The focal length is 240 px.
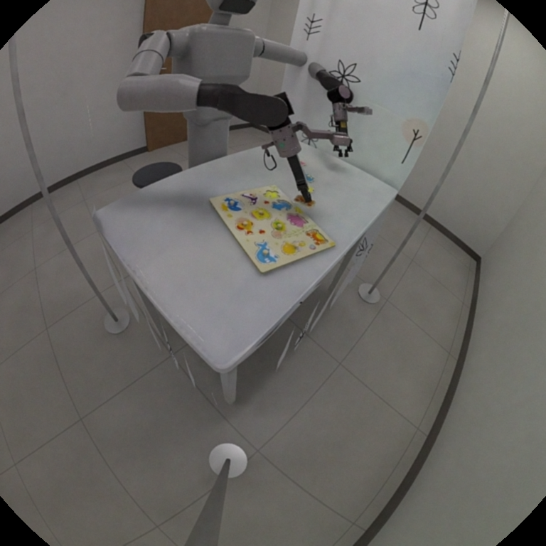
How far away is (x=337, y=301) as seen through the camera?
56.15 inches

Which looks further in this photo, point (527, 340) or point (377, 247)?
point (377, 247)

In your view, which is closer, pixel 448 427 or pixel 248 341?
pixel 248 341

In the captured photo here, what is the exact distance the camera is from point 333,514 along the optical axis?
2.168 feet

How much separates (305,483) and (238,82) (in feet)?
5.290

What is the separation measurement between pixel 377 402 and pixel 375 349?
0.308 m

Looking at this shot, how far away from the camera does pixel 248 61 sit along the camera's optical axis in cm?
62.4

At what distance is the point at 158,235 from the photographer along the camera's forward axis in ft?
1.774

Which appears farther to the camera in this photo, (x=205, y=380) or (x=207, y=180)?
(x=205, y=380)

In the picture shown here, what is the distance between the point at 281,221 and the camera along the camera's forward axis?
62.6cm

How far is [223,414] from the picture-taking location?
931mm

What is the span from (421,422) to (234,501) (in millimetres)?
1016

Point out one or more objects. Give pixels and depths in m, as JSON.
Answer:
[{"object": "cream wooden puzzle board", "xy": [290, 216], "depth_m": 0.654}]

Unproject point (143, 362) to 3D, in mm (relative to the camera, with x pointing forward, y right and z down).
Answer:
(1009, -630, 433)

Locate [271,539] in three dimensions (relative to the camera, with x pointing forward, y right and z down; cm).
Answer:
(56.4, -0.7, 110.6)

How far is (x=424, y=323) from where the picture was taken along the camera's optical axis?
1410 millimetres

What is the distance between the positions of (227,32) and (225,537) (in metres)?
1.841

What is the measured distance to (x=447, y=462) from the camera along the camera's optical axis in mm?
623
